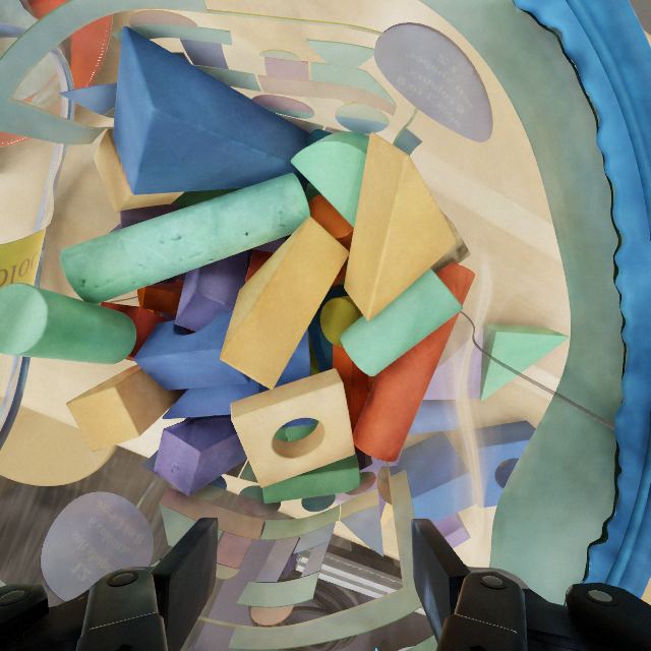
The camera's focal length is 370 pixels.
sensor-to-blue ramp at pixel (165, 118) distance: 15.5 centimetres
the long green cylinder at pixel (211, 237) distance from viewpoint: 22.8 centimetres
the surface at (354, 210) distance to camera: 23.5 centimetres
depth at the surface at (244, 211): 22.9 centimetres
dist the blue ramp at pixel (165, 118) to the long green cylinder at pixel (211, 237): 8.0 centimetres
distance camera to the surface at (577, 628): 7.0 centimetres
